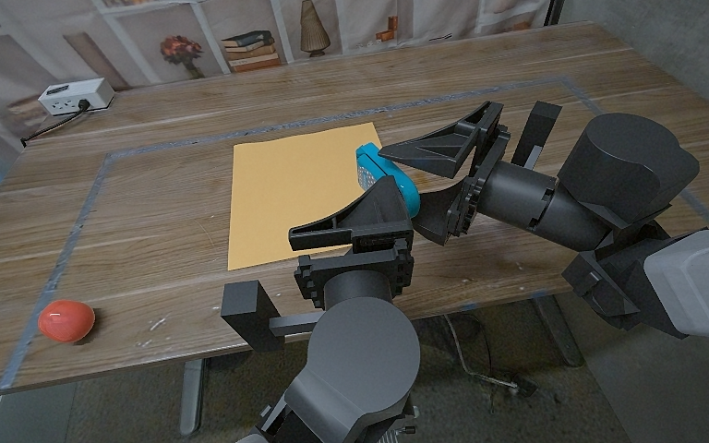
Kindly provide the distance between pixel (127,221) and the white power strip box seen at (74,101). (in millimetres) Just the number.
Answer:
449
What is the depth value of pixel (289,431) in millimetres? Just the number.
Answer:
208
Now find how far pixel (267,250) is from the red ball seen at (77,317). (in millimetres) Just the number.
Answer:
263
Which is farther away in this picture, the white power strip box seen at (74,101) or the red ball seen at (77,317)?
Answer:
white power strip box
